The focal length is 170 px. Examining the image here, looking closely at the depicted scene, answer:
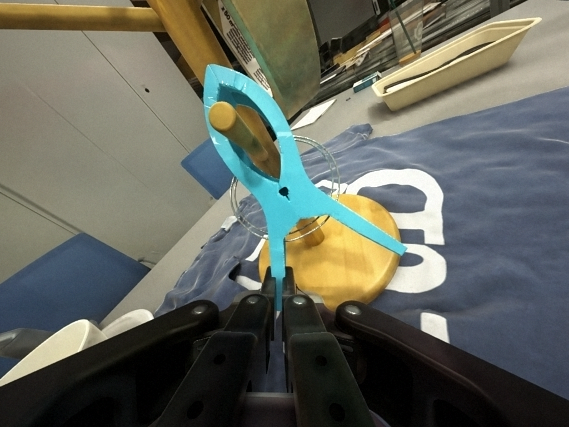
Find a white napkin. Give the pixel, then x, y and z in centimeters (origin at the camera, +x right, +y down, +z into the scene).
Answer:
(309, 119), at (10.5, -39.1, 72.1)

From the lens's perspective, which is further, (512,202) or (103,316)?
(103,316)

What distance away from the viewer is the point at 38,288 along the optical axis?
21.96 inches

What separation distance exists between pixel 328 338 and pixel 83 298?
940 mm

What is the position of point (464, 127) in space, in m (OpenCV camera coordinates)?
(0.245, -0.118, 0.236)

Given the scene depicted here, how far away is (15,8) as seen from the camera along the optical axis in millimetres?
85

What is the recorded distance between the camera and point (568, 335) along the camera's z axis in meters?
0.087

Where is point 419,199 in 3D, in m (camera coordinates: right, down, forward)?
(0.144, -0.015, 0.185)

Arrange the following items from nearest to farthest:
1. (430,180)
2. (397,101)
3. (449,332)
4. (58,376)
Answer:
(58,376) < (449,332) < (430,180) < (397,101)

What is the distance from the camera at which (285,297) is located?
7.6 centimetres

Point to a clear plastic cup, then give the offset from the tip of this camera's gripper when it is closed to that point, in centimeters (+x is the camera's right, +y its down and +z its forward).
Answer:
[405, 41], offset (41.1, -62.5, 47.3)

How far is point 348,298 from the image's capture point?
0.461ft

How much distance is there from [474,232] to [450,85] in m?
0.367

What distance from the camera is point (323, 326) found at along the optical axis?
53 millimetres

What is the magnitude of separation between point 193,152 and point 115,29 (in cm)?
83.2

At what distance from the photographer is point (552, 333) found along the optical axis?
0.090 metres

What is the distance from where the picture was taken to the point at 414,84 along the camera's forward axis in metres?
0.333

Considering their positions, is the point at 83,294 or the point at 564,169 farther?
the point at 83,294

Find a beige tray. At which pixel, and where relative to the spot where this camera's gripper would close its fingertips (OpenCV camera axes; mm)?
(494, 58), offset (359, -307, 181)

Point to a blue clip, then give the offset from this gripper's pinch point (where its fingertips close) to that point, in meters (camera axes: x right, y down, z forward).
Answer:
[298, 199], offset (0.010, -0.051, -0.031)

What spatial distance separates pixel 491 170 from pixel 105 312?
1035 millimetres
